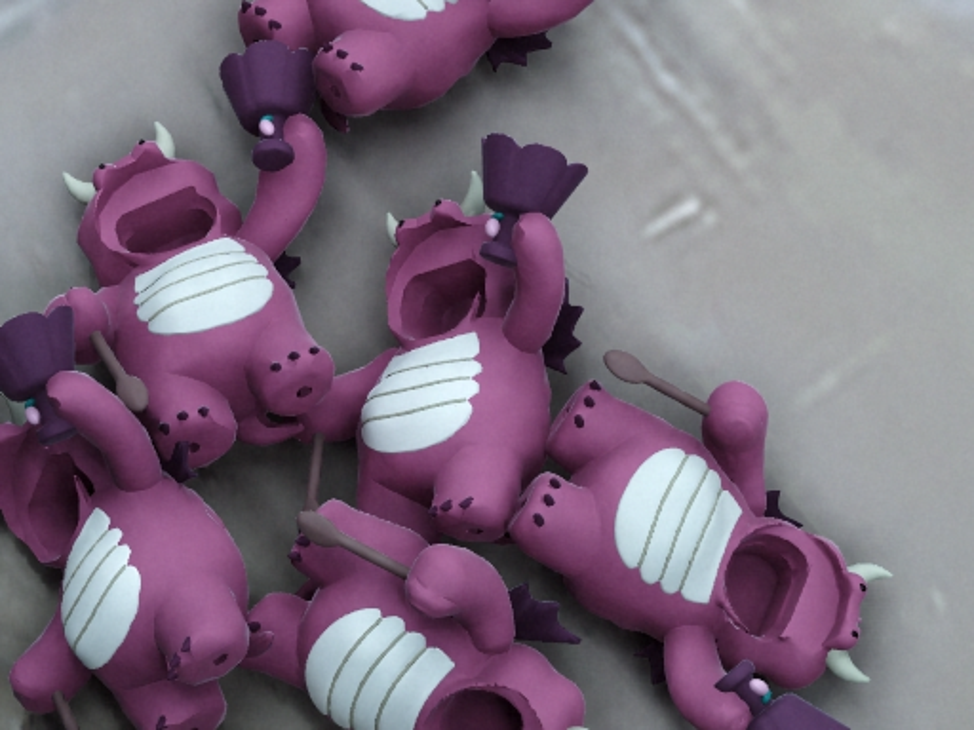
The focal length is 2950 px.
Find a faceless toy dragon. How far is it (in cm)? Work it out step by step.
Pixel: (451, 613)
Endpoints: (284, 593), (585, 706)
Apparent size = √((585 - 284)² + (706 - 593)²) = 322 px
True size ≈ 6.8 cm
Distance from the camera = focal length · true size / apparent size = 2950 · 6.8 / 322 = 62.3 cm
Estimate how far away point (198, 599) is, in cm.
58.4
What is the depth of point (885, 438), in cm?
64.2
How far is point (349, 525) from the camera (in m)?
0.598
